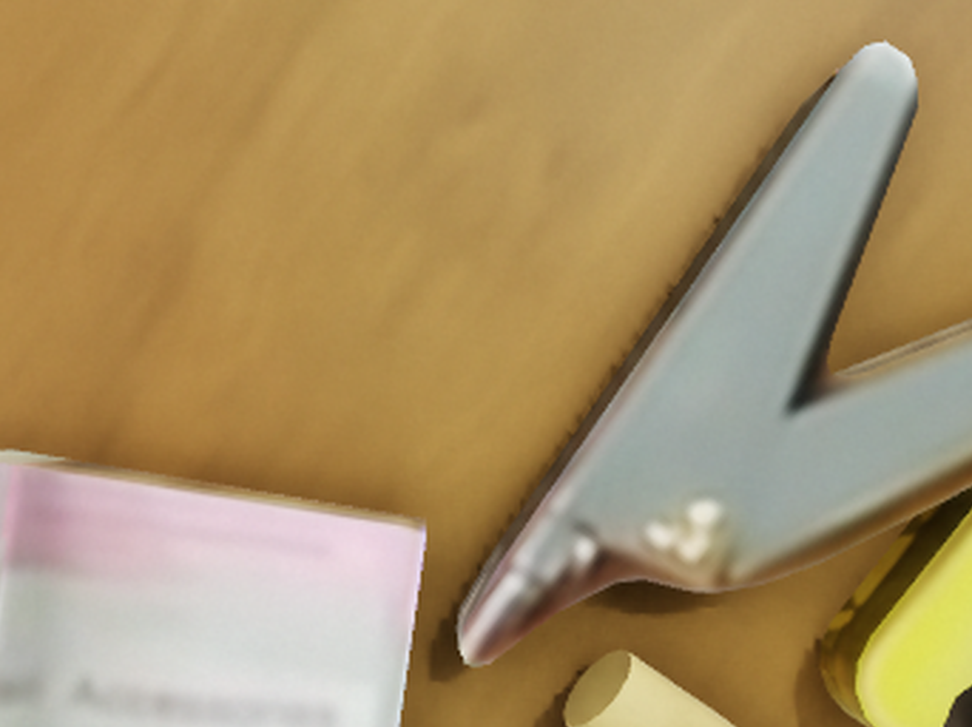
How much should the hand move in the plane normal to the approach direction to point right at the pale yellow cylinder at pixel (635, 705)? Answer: It's 3.7 cm to the right and 2.5 cm down in the gripper's frame.
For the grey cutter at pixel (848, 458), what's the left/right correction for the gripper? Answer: It's 6.9 cm to the right.
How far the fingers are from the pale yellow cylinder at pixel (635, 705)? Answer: That's about 4.6 cm.
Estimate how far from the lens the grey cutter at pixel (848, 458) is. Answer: Around 11.6 cm.
